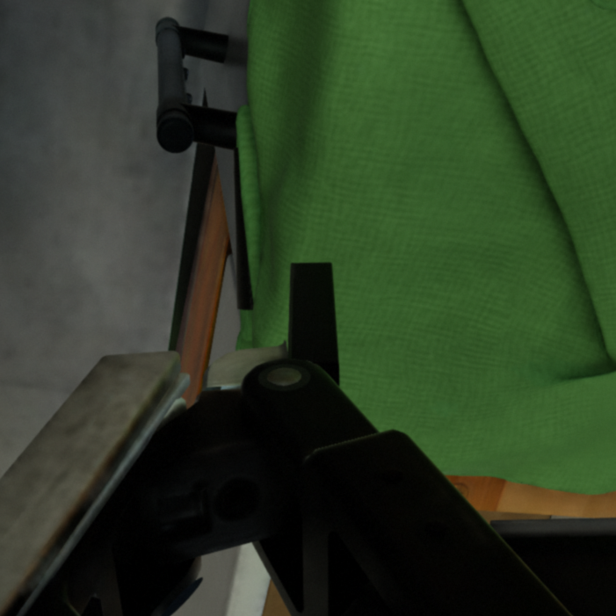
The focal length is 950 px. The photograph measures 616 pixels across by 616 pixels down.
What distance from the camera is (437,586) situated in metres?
0.082

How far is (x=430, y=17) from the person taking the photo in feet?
0.723

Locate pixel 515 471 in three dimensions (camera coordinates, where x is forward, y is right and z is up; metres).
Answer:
(0.283, 0.062, -0.049)

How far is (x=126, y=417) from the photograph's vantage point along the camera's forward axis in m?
0.108

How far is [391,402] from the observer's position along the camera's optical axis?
0.858 ft

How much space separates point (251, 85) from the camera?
0.866ft

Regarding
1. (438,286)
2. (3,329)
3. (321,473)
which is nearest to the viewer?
(321,473)

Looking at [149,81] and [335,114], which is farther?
[149,81]

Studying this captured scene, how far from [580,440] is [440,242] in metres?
0.075

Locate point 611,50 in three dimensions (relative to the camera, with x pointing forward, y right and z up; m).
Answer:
(0.223, 0.070, 0.060)

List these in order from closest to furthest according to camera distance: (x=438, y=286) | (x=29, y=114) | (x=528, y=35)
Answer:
(x=528, y=35) → (x=438, y=286) → (x=29, y=114)

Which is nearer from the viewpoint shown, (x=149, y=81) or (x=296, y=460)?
(x=296, y=460)

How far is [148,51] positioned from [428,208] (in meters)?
0.588

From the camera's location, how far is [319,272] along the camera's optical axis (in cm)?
15.8

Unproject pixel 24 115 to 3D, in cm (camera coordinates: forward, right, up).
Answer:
(78.5, -23.2, 15.7)

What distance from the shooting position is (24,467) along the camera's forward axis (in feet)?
0.324

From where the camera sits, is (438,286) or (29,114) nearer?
(438,286)

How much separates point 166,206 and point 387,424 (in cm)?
60.5

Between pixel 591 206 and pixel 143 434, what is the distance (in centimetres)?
16.4

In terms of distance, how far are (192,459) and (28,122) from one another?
726mm

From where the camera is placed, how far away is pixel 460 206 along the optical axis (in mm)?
242

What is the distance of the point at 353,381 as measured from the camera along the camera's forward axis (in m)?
0.260

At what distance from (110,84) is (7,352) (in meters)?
0.269
